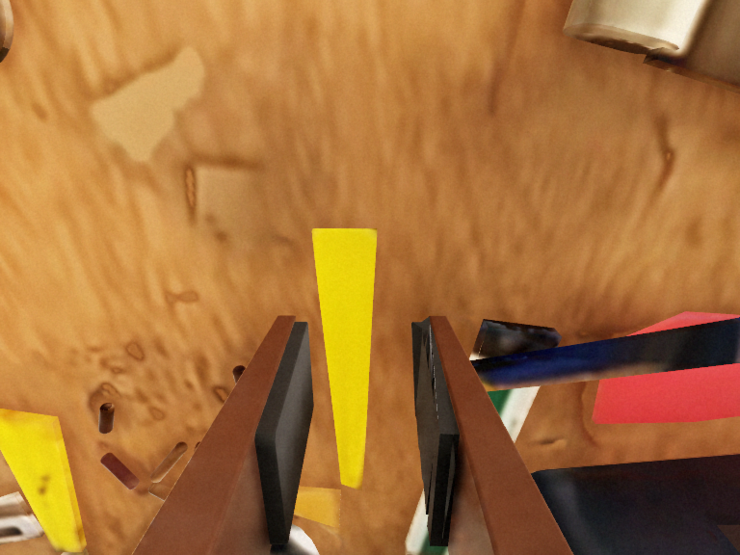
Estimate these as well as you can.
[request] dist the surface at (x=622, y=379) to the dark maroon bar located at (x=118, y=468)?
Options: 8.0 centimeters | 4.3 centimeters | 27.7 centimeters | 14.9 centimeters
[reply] 14.9 centimeters
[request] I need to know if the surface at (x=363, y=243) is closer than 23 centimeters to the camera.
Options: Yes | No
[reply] Yes
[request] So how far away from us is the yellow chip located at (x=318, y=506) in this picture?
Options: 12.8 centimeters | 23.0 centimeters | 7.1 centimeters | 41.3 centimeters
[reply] 12.8 centimeters
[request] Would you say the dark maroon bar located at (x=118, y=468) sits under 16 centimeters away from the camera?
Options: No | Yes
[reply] Yes
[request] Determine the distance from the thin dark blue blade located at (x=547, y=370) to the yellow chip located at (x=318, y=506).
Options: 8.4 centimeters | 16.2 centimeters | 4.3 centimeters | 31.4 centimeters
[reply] 8.4 centimeters
